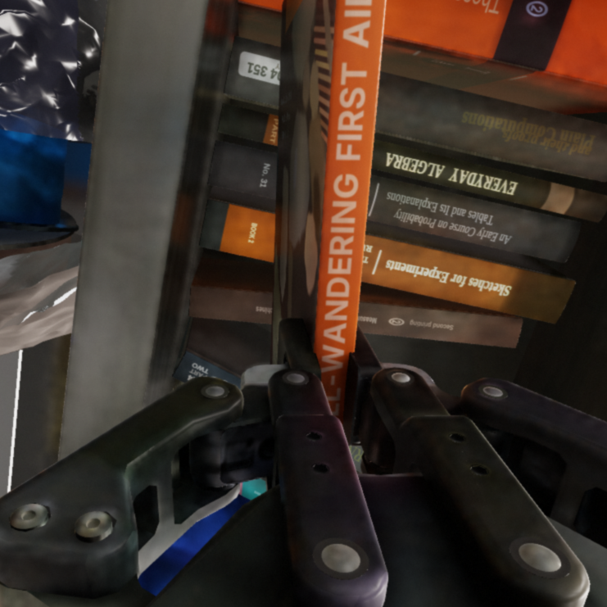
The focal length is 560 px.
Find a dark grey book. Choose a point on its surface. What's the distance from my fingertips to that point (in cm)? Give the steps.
Where the fingertips would meet: at (314, 348), depth ~ 17.1 cm
Dark grey book: at (482, 224), depth ~ 35.2 cm
Forward = object depth - fingertip depth = 35.2 - 17.1 = 18.1 cm
Right of the fingertips ~ 13.2 cm
Down from the fingertips ~ -7.7 cm
Straight-line distance = sqrt(forward**2 + right**2 + down**2) = sqrt(18.1**2 + 13.2**2 + (-7.7)**2) = 23.7 cm
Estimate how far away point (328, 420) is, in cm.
10.0
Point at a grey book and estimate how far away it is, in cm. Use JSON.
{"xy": [475, 116], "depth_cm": 31.7}
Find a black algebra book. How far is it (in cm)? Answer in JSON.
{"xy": [525, 191], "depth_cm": 33.6}
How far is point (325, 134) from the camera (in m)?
0.128
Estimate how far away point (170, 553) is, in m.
0.397
